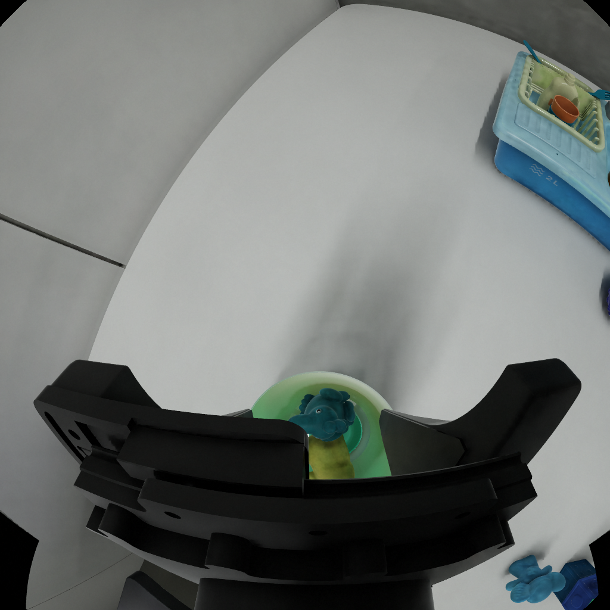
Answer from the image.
Looking at this photo, what's the depth of the orange toy cup at (565, 114) (inches)?
=> 7.5 inches
Which sits further from the lens, the dark teal toy at (327, 408) or pixel (284, 541)?
=> the dark teal toy at (327, 408)
How far does the camera sit from pixel (109, 218) (inches)?
=> 14.5 inches
